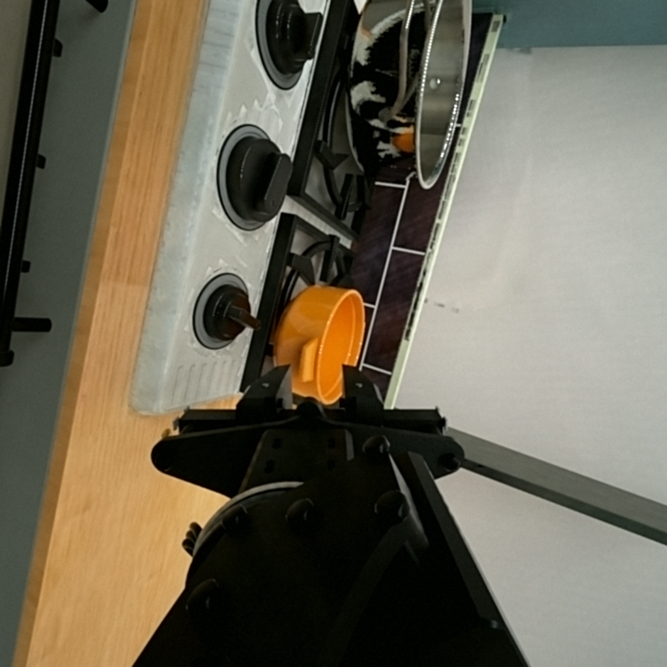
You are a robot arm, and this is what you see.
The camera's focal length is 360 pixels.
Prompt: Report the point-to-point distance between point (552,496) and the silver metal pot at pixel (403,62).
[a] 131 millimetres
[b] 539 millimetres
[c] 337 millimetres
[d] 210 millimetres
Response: [c] 337 millimetres

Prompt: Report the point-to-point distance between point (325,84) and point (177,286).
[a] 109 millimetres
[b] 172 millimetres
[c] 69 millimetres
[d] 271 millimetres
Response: [b] 172 millimetres

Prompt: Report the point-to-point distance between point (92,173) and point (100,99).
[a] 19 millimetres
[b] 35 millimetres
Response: [b] 35 millimetres

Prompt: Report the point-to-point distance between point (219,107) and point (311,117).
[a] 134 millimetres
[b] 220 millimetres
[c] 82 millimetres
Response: [c] 82 millimetres

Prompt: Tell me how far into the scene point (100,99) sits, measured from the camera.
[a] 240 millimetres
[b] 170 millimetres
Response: [b] 170 millimetres

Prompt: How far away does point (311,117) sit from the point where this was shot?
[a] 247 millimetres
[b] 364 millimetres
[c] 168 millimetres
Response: [a] 247 millimetres

